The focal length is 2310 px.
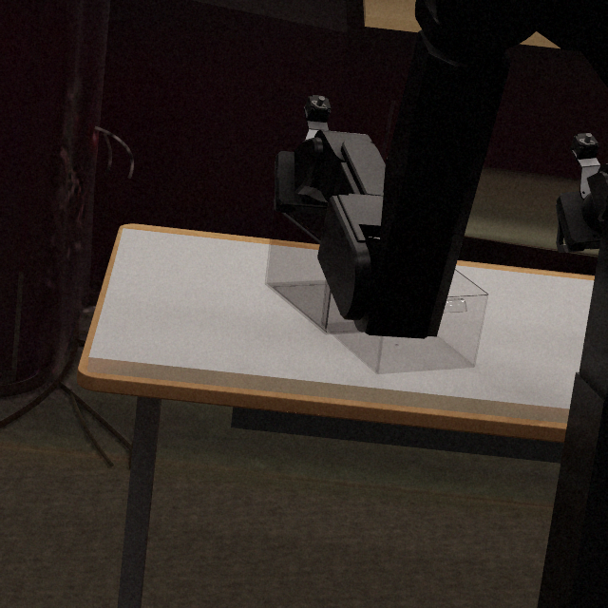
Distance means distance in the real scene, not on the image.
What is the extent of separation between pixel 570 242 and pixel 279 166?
37.0 centimetres

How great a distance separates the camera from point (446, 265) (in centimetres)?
237.3

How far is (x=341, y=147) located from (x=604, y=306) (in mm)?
475

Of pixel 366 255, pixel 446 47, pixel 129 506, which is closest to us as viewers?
pixel 446 47

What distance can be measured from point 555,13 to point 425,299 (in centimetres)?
33.5

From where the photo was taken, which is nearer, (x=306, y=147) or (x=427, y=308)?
(x=427, y=308)

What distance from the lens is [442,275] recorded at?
7.801 feet

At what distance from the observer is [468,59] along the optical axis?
7.354 ft

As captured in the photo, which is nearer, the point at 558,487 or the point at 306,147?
the point at 558,487

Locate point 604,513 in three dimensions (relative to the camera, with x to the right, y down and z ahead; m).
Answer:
(0.301, 0.210, 2.315)

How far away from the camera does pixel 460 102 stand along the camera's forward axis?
7.414ft

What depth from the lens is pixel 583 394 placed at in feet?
7.597

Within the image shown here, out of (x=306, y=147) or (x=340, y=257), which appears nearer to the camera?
(x=340, y=257)

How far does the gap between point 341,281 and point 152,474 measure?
2.484 ft

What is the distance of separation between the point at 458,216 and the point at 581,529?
33.8cm

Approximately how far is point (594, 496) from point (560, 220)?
2.056 ft

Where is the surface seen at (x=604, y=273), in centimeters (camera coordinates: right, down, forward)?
(29.6, -3.0, 227.6)

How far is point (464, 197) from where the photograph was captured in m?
2.328

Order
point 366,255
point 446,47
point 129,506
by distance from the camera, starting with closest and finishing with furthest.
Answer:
point 446,47 < point 366,255 < point 129,506

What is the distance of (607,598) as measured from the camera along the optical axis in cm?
235.3

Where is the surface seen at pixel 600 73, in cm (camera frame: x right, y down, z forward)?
(29.1, -22.6, 226.4)

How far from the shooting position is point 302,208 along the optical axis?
2772 mm

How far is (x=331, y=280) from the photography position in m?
2.475
